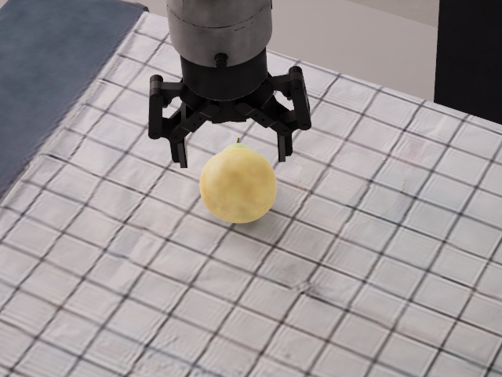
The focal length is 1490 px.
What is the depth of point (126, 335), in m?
1.368
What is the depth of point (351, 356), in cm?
133.9
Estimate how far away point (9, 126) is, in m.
1.546
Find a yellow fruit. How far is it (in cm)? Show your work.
Pixel: (230, 179)
Endpoints: (211, 158), (265, 213)
Size in the image = sqrt((265 - 211)^2 + (213 - 158)^2) = 77 px
Real size ≈ 7.4 cm
Distance = focal length * real size / size in the image = 1490 * 7.4 / 77 = 143.2 cm
